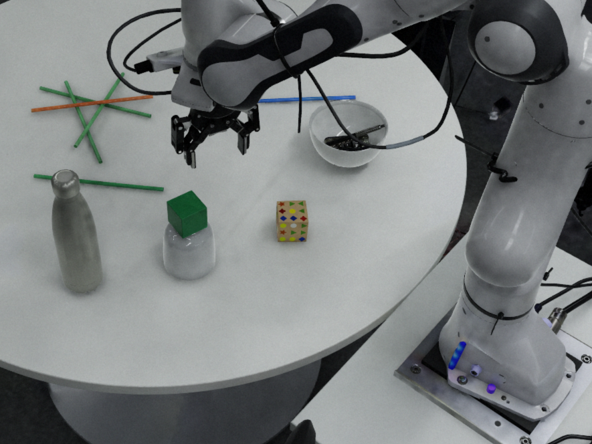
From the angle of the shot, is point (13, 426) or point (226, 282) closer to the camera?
point (226, 282)

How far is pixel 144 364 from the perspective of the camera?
152.5 centimetres

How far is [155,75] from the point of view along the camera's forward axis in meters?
2.02

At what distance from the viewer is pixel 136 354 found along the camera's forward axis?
1.54 meters

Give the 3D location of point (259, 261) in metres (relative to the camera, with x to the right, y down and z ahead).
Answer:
(-0.066, 0.071, 1.683)

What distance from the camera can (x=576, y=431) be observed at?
4.871 ft

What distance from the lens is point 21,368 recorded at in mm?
1511

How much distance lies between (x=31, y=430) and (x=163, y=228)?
0.82 metres

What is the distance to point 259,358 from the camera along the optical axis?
1543 mm

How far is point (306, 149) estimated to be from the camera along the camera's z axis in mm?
1888

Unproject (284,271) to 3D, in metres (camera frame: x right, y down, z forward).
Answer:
(-0.020, 0.088, 1.671)

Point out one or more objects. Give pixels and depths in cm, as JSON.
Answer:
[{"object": "silver metal bottle", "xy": [75, 263], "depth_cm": 154.8}, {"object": "patterned cube", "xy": [296, 225], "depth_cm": 168.6}]

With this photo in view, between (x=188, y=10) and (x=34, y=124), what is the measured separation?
28.08 inches

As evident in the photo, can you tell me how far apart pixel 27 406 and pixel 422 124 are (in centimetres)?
117.7

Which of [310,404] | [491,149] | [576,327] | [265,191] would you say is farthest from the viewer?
[491,149]

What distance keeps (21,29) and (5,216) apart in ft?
1.90

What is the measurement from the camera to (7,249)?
1.68 metres

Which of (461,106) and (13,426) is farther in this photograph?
(461,106)
